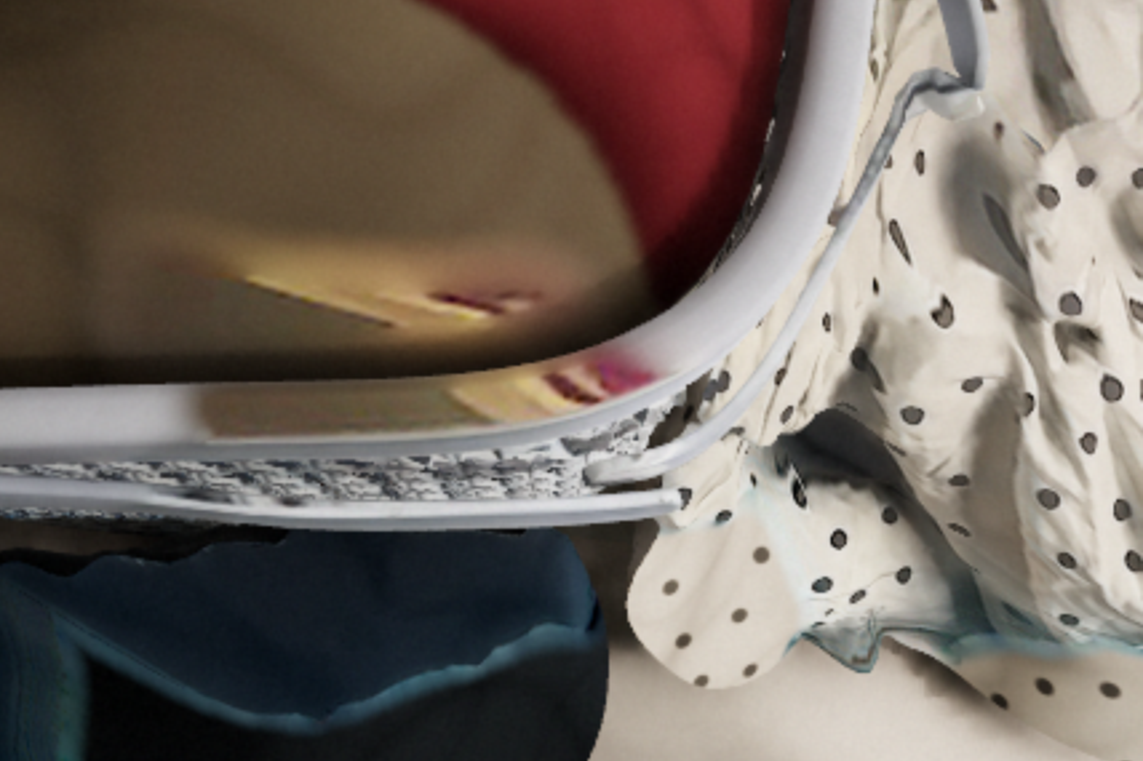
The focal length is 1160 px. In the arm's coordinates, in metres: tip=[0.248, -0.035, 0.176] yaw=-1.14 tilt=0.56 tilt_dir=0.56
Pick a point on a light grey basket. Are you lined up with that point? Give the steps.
Light grey basket: pixel (546, 431)
Spot straight below the gripper: (540, 744)
Gap right in the picture ≈ 0.005 m
Gap up in the picture ≈ 0.043 m
Picture right, in the arm's axes = (cos(yaw), sin(yaw)) = (cos(-1.14), sin(-1.14)) = (0.418, -0.909)
Picture up, in the arm's axes = (-sin(yaw), cos(yaw)) = (0.909, 0.418)
Move = gap right × picture right + gap up × picture up = 0.005 × (0.418, -0.909) + 0.043 × (0.909, 0.418) = (0.041, 0.013) m
Target = tip + move = (0.248, -0.035) + (0.041, 0.013) = (0.289, -0.022) m
Length of the move = √(0.041² + 0.013²) = 0.043 m
Lined up (within 0.02 m)? 0.043 ≥ 0.02, so no
